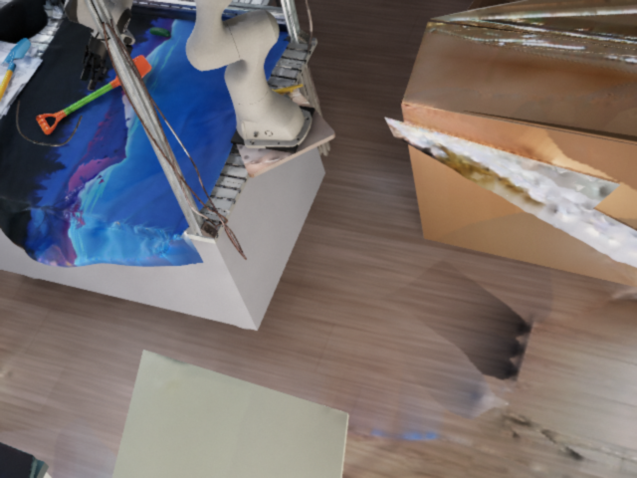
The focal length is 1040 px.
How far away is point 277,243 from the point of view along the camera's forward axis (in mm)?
3438

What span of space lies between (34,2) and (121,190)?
88.9cm

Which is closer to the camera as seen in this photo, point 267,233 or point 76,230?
point 76,230

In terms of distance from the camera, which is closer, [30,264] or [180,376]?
[180,376]

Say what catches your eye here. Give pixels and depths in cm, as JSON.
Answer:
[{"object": "orange-green shovel", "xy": [41, 120], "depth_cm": 322.4}, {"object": "blue-yellow shovel", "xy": [18, 54], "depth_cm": 340.2}]

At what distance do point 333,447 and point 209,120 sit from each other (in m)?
1.111

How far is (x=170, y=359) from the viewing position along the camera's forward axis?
9.027 ft

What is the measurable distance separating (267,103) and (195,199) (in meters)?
0.340

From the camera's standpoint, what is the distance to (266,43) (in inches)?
108.96

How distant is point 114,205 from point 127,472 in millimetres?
799

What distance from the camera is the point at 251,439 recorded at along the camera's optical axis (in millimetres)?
2571

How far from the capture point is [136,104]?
246.9 centimetres

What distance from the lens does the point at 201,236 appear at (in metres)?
2.870

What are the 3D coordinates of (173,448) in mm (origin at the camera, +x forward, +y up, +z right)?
(2596, -522, -361)

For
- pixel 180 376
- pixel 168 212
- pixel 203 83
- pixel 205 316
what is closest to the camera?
pixel 180 376

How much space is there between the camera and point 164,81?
3.264 m

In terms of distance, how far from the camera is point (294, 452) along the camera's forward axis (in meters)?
2.530

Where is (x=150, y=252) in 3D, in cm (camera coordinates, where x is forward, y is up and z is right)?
(296.5, -3.8, -47.8)
